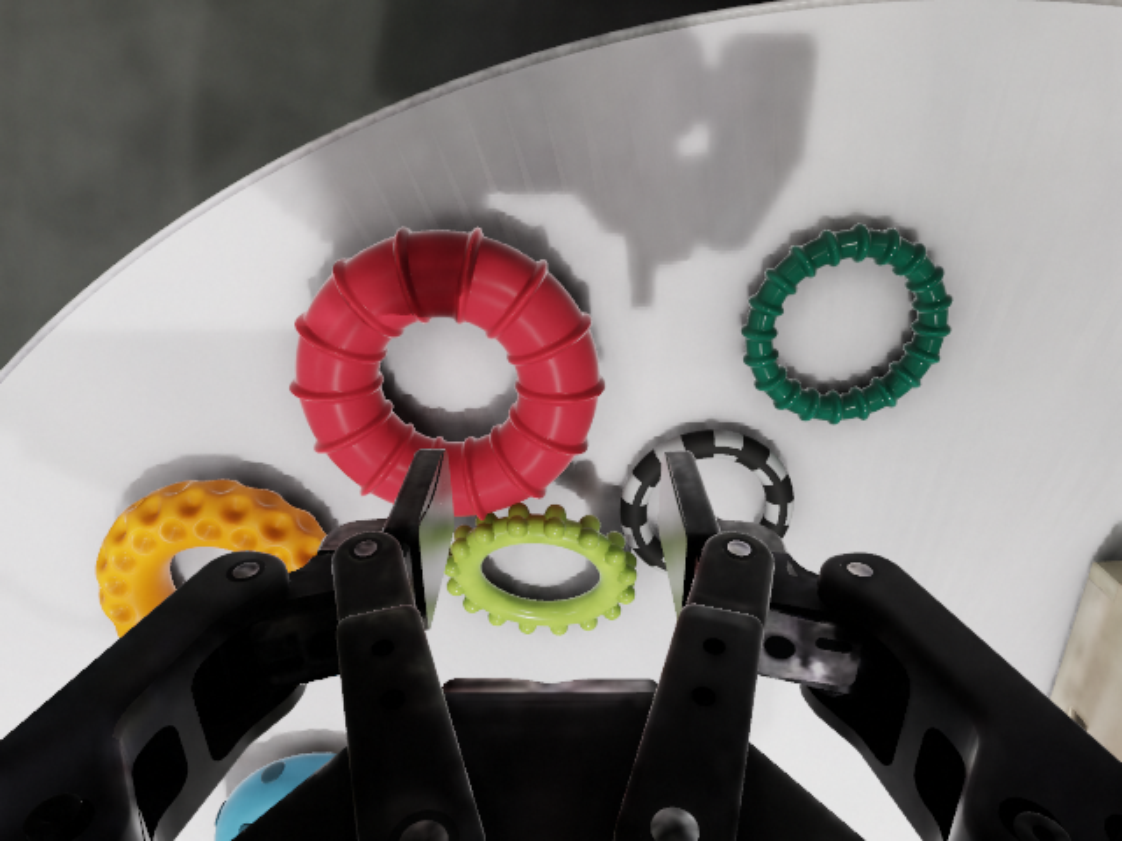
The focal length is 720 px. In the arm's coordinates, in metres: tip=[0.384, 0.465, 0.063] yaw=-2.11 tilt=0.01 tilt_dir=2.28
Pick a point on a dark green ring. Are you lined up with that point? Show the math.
Dark green ring: pixel (833, 409)
Where the gripper would land: (556, 399)
Error right in the picture ≈ 0.088 m
Error up in the picture ≈ -0.011 m
Picture right, in the arm's axes = (cos(yaw), sin(yaw)) = (cos(-2.11), sin(-2.11)) = (-0.513, -0.858)
Picture up, in the arm's axes = (-sin(yaw), cos(yaw)) = (0.858, -0.513)
Move = error right · picture right + error up · picture up = 0.088 · (-0.513, -0.858) + (-0.011) · (0.858, -0.513) = (-0.055, -0.070) m
Target = tip + move = (0.384, 0.465) + (-0.055, -0.070) = (0.329, 0.395) m
Length of the move = √((-0.055)² + (-0.070)²) = 0.089 m
Lined up (within 0.02 m)? 0.089 ≥ 0.02, so no
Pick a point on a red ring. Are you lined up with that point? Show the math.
Red ring: pixel (388, 447)
Where the gripper would land: (556, 399)
Error right in the picture ≈ -0.053 m
Error up in the picture ≈ -0.019 m
Picture right, in the arm's axes = (cos(yaw), sin(yaw)) = (cos(-2.11), sin(-2.11)) = (-0.513, -0.858)
Picture up, in the arm's axes = (-sin(yaw), cos(yaw)) = (0.858, -0.513)
Move = error right · picture right + error up · picture up = -0.053 · (-0.513, -0.858) + (-0.019) · (0.858, -0.513) = (0.011, 0.055) m
Target = tip + move = (0.384, 0.465) + (0.011, 0.055) = (0.395, 0.520) m
Length of the move = √(0.011² + 0.055²) = 0.056 m
Lined up (within 0.02 m)? 0.056 ≥ 0.02, so no
